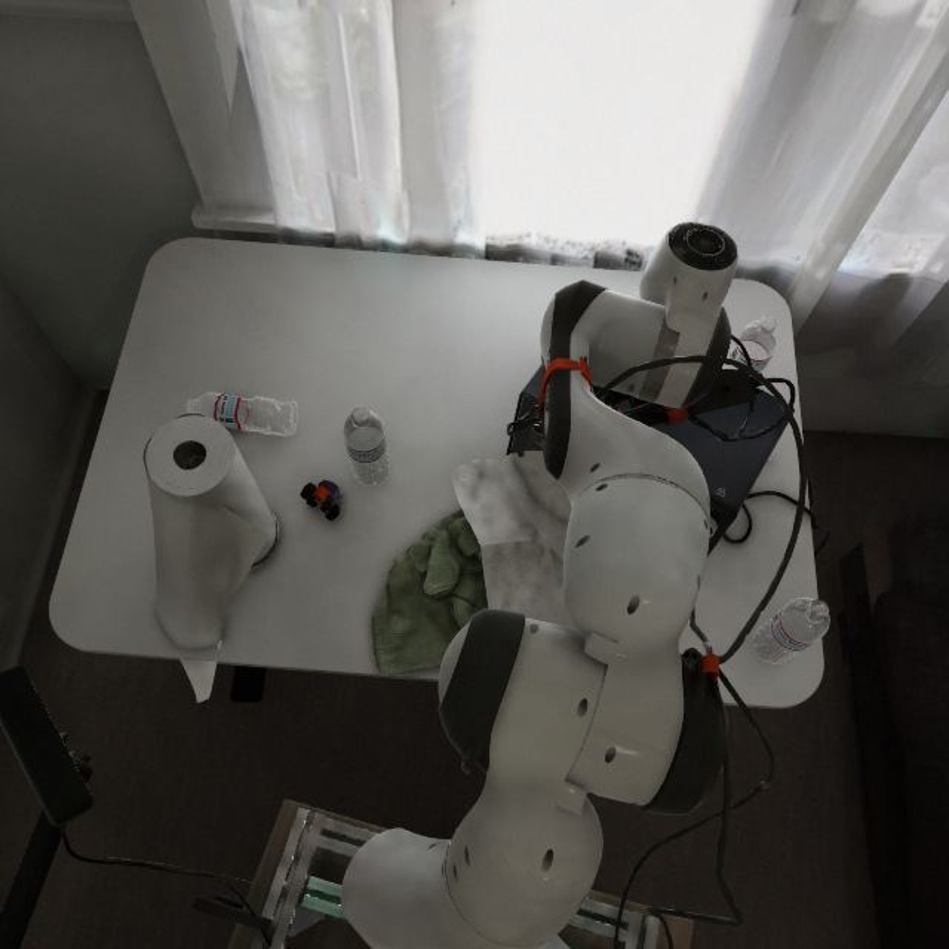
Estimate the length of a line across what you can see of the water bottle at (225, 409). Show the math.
Physical size ≈ 18.7 cm
Opposite edges: (186, 404), (297, 420)
Size in pixels = sqrt((297 - 186)^2 + (420 - 404)^2) = 112 px
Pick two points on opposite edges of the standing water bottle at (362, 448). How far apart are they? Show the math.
Physical size ≈ 6.2 cm
Opposite edges: (347, 452), (386, 444)
Size in pixels = sqrt((386 - 347)^2 + (452 - 444)^2) = 40 px
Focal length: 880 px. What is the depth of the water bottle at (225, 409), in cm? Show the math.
Depth = focal length * physical size / size in pixels = 880 * 18.7 / 112 = 146.9 cm
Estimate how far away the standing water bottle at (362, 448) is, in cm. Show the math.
Depth = focal length * physical size / size in pixels = 880 * 6.2 / 40 = 136.4 cm
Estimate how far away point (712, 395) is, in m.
0.996
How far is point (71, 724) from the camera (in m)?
2.009
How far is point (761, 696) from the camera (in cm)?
132.8
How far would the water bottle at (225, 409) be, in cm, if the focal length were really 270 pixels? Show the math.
Depth = focal length * physical size / size in pixels = 270 * 18.7 / 112 = 45.1 cm
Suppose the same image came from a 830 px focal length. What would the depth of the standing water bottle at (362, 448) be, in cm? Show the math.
Depth = focal length * physical size / size in pixels = 830 * 6.2 / 40 = 128.7 cm
